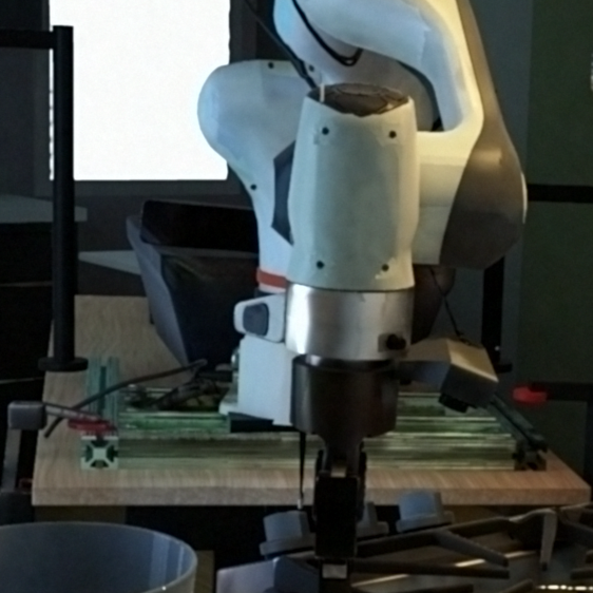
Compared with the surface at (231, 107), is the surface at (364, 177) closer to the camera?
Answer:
Yes.
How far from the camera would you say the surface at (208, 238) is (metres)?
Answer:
~1.96 m.
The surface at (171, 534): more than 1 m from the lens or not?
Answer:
Yes.
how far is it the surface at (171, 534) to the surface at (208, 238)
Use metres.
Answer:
~0.47 m.
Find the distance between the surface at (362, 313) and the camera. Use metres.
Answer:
~1.03 m.
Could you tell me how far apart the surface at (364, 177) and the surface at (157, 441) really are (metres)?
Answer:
~0.72 m.
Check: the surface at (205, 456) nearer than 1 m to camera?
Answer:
No.
